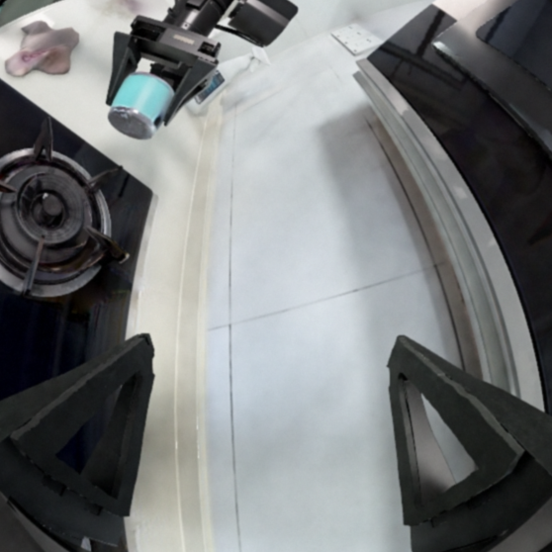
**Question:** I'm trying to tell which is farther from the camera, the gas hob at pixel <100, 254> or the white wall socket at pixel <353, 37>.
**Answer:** My answer is the white wall socket.

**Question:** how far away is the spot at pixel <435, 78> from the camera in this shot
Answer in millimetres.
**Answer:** Looks like 232 millimetres.

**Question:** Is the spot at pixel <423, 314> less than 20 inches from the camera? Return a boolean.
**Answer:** True

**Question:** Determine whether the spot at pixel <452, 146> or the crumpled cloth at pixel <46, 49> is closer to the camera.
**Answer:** The spot at pixel <452, 146>, I think.

